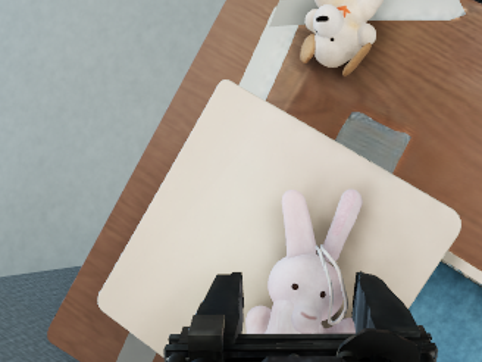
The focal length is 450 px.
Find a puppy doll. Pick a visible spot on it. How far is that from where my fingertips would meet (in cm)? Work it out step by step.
Where the fingertips would meet: at (298, 292), depth: about 20.8 cm
Puppy doll: at (341, 33), depth: about 31.2 cm
Forward = object depth - fingertip depth = 31.2 - 20.8 = 10.4 cm
Right of the fingertips: about 3.1 cm
Down from the fingertips: about -16.1 cm
Distance = sqrt(forward^2 + right^2 + down^2) = sqrt(10.4^2 + 3.1^2 + (-16.1)^2) = 19.4 cm
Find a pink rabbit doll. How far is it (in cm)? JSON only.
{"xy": [318, 283], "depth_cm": 21.1}
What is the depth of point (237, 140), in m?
0.245
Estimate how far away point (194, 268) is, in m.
0.247
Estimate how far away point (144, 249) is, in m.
0.253
